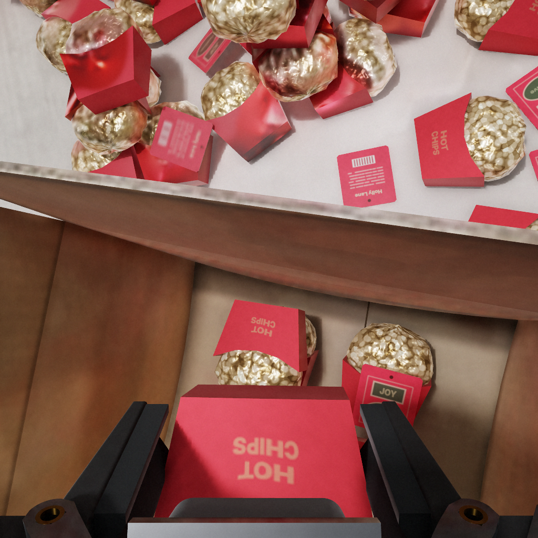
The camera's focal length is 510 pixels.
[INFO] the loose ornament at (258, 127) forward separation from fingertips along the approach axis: 34.7cm.
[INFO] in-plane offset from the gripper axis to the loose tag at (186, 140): 8.0cm left / 10.4cm up.
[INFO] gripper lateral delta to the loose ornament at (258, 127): 0.9cm left.
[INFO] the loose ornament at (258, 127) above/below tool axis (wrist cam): 11.6cm up.
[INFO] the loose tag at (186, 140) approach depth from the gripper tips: 35.6cm.
